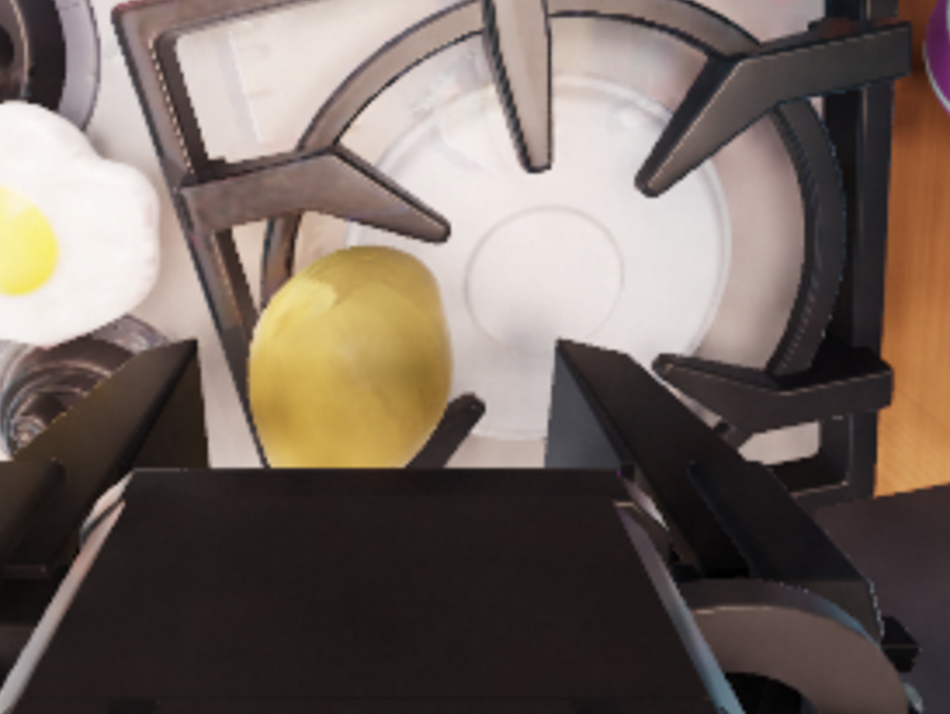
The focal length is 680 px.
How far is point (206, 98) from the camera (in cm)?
12.9
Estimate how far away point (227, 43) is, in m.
0.13
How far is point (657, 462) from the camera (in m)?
0.07
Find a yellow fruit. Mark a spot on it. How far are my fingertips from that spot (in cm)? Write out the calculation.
Where the fingertips would meet: pixel (376, 423), depth: about 10.8 cm
Yellow fruit: pixel (355, 365), depth: about 9.7 cm
Ahead = object depth - fingertip depth = 9.7 - 10.8 = -1.1 cm
Right of the fingertips: about -0.3 cm
Down from the fingertips: about -1.0 cm
Straight-line distance = sqrt(ahead^2 + right^2 + down^2) = sqrt((-1.1)^2 + (-0.3)^2 + (-1.0)^2) = 1.5 cm
